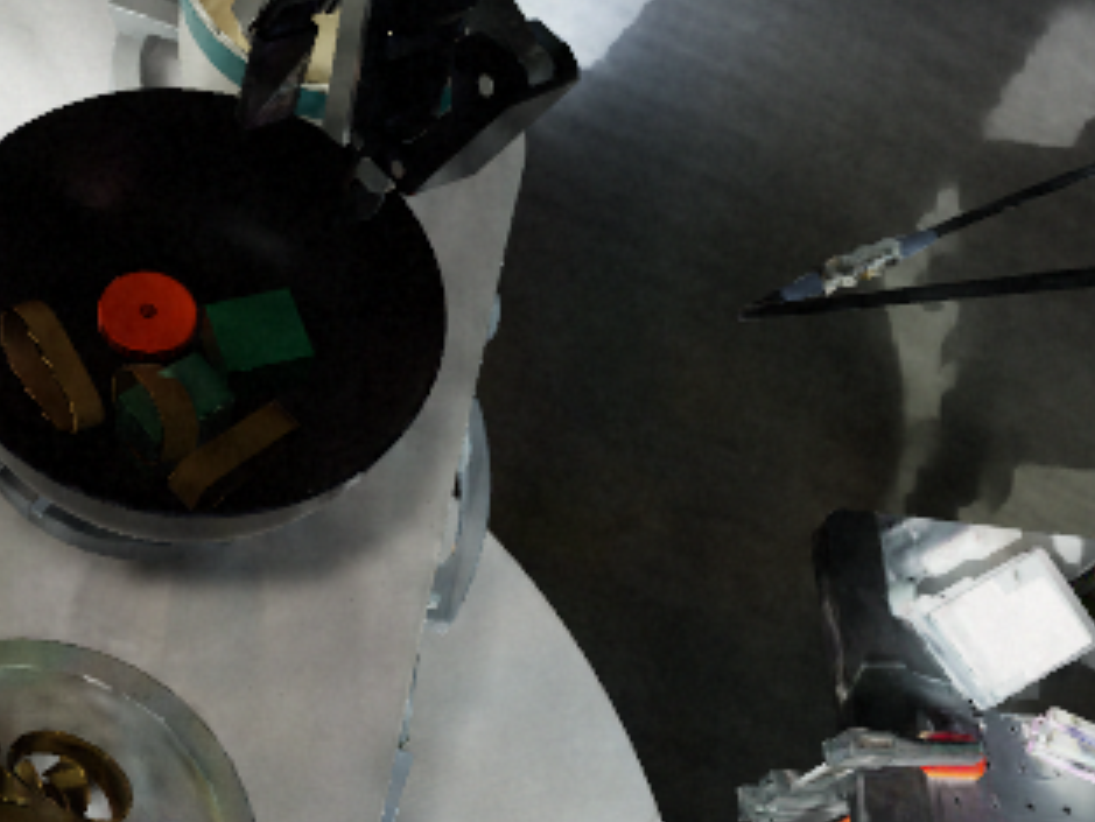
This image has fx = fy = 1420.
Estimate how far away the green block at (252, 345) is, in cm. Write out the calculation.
Physical span: about 3.6 cm
Edge pixels: (208, 356), (305, 332)
Span in the image = sqrt((305 - 208)^2 + (356 - 332)^2) = 100 px
Distance from the camera = focal length * physical span / span in the image = 1420 * 3.6 / 100 = 51.1 cm
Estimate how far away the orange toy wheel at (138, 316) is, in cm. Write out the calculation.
Physical span: about 3.7 cm
Edge pixels: (97, 316), (199, 316)
Span in the image = 199 - 97 = 102 px
Distance from the camera = focal length * physical span / span in the image = 1420 * 3.7 / 102 = 51.5 cm
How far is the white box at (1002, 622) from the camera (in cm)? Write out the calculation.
Physical span: about 7.7 cm
Edge pixels: (976, 577), (1035, 680)
Span in the image = sqrt((1035 - 976)^2 + (680 - 577)^2) = 119 px
Distance from the camera = focal length * physical span / span in the image = 1420 * 7.7 / 119 = 91.9 cm
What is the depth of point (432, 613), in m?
0.65
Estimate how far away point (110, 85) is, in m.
0.61
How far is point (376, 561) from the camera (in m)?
0.53
